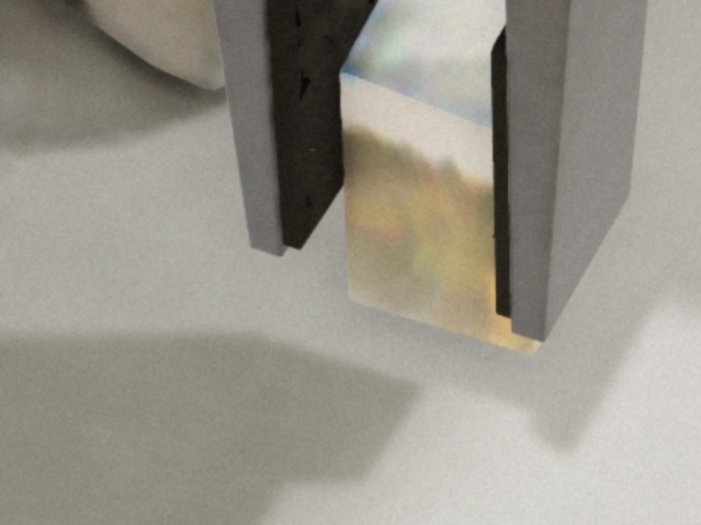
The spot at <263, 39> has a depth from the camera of fifty-seven centimetres.
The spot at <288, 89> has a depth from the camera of fifty-eight centimetres.
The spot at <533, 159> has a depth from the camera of fifty-seven centimetres.
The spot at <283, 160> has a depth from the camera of fifty-nine centimetres.
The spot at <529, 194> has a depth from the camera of fifty-seven centimetres.
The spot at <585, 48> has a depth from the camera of fifty-six centimetres.
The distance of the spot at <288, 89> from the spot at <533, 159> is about three centimetres.
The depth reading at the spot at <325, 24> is fifty-eight centimetres.
